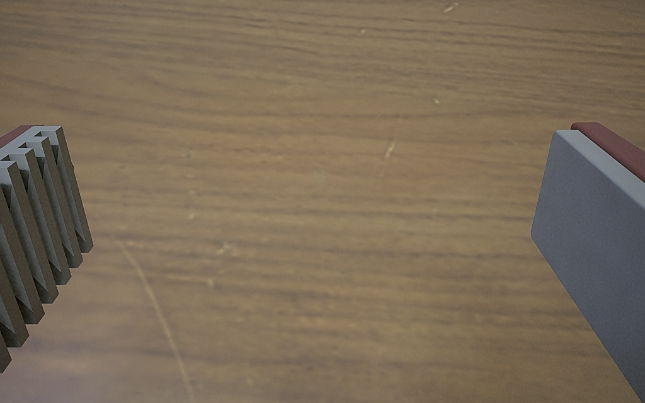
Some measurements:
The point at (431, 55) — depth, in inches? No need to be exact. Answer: 8in
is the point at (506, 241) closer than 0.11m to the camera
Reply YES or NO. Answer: NO
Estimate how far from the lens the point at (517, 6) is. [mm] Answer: 222mm
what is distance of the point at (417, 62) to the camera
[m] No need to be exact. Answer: 0.20m
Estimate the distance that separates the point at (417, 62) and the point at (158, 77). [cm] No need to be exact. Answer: 10cm
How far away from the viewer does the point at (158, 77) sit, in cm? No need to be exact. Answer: 19cm
